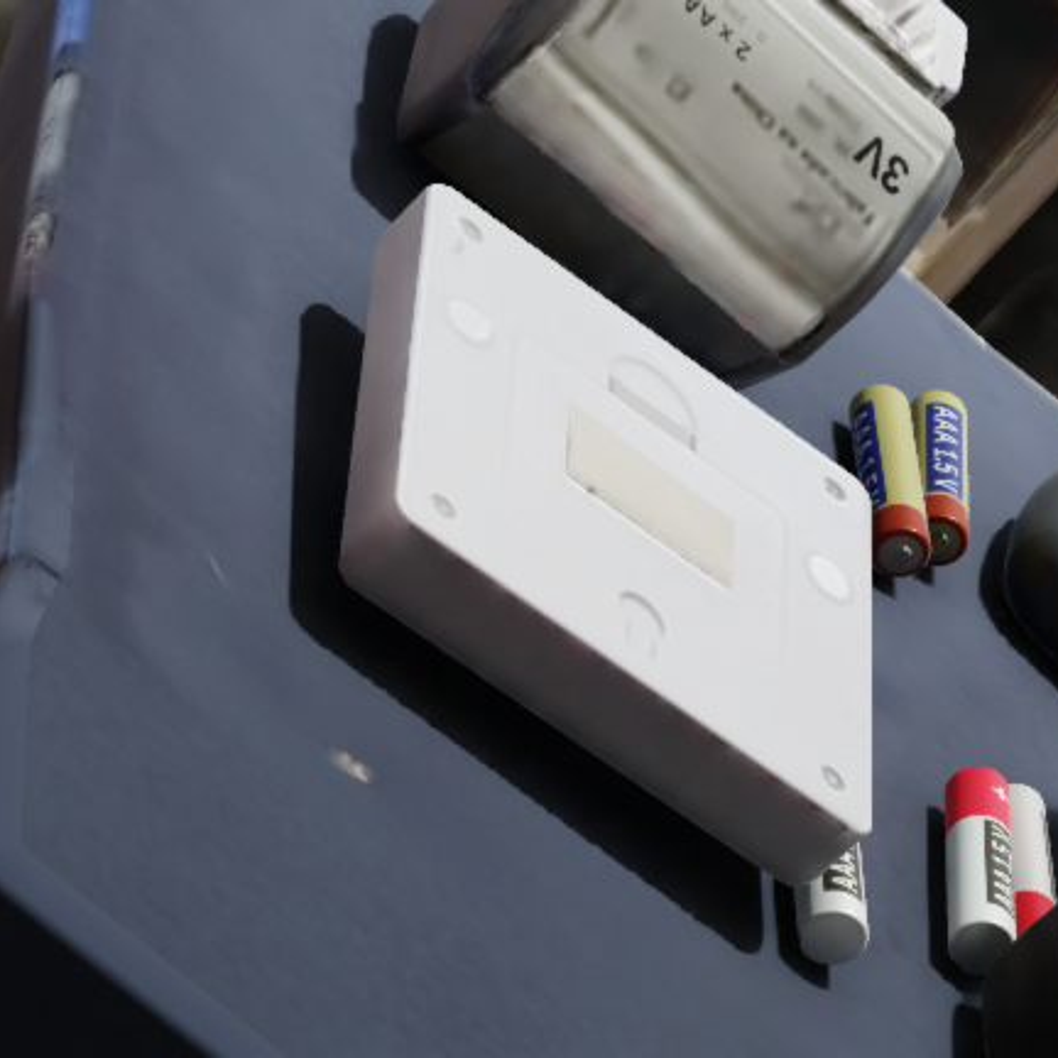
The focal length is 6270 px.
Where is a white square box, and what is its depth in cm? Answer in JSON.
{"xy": [591, 532], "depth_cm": 86.6}
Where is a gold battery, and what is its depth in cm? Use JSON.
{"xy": [885, 473], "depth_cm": 99.2}
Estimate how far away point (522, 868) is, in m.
0.834
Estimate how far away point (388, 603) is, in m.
0.844
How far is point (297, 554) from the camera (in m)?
0.851
